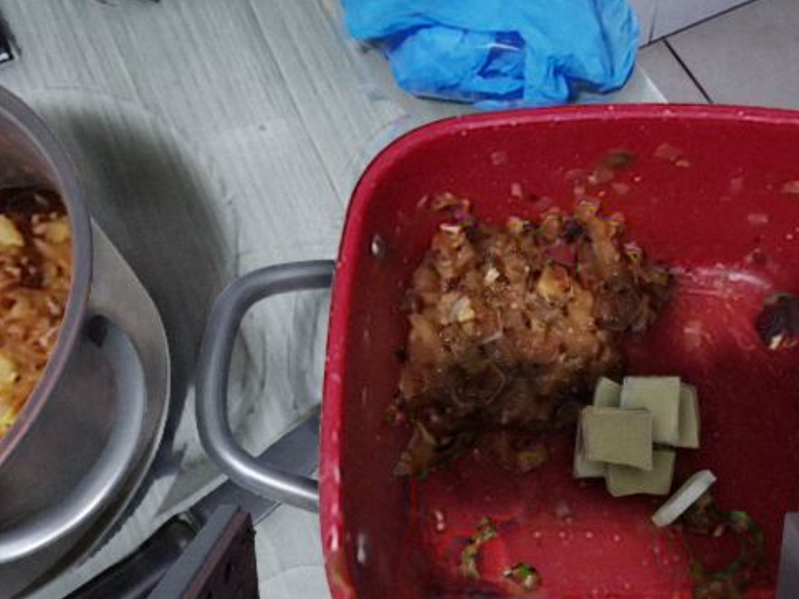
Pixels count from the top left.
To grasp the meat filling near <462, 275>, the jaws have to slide left.
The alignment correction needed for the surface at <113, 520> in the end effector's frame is 182 mm left and 106 mm down.
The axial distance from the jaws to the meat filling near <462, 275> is 270 mm.
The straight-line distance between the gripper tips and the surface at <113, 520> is 299 mm.
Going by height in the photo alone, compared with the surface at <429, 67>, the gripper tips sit lower.
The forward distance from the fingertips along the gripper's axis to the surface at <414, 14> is 365 mm.
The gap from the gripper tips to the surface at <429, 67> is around 372 mm.
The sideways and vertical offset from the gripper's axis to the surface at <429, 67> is 45 mm left and 92 mm up.
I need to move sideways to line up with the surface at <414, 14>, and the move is 53 mm left.
